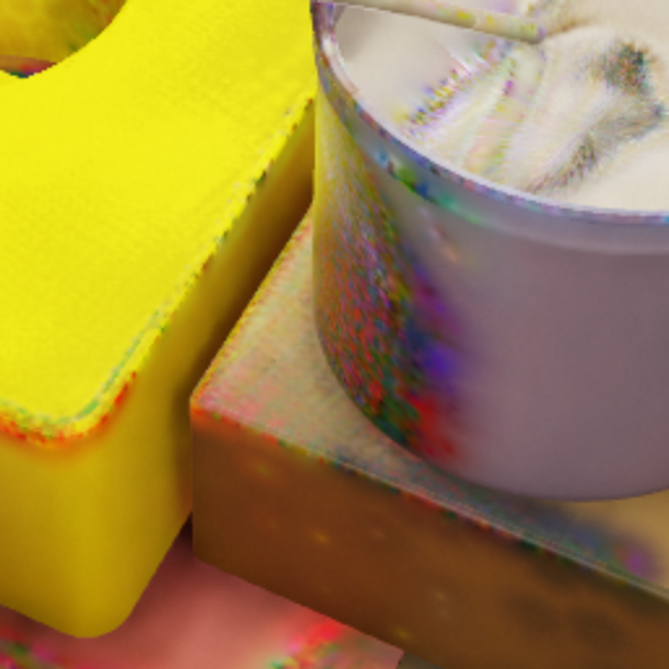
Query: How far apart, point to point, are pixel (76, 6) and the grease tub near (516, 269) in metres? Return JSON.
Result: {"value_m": 0.280}
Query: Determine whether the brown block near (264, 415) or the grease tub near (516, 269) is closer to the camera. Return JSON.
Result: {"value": "grease tub"}
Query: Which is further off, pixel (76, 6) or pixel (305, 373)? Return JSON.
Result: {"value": "pixel (76, 6)"}
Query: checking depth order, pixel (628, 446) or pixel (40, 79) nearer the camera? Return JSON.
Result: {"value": "pixel (628, 446)"}
